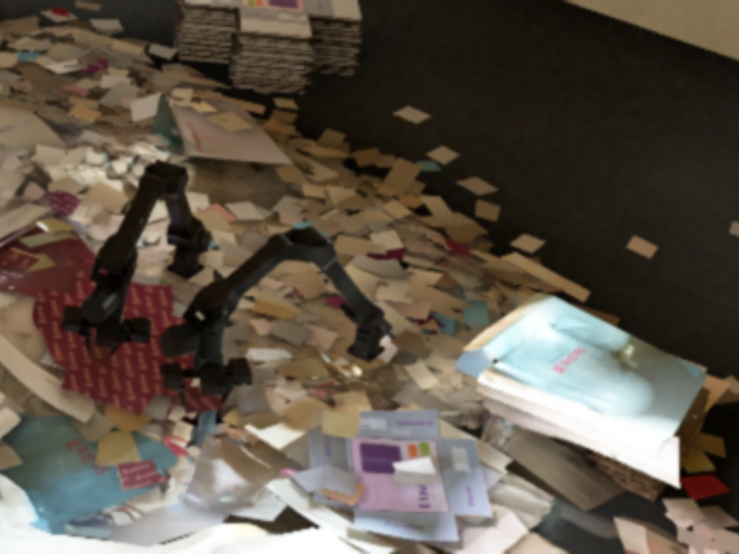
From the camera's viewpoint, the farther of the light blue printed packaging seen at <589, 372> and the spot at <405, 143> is the spot at <405, 143>.
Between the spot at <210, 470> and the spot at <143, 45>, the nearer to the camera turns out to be the spot at <210, 470>.
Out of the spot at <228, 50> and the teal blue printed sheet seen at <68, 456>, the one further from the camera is the spot at <228, 50>.
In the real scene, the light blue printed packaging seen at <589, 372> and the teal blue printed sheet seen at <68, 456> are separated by 1.12 m, point to point.
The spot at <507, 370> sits 4.18 m from the camera.
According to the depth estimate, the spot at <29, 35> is 5.63 m from the camera.
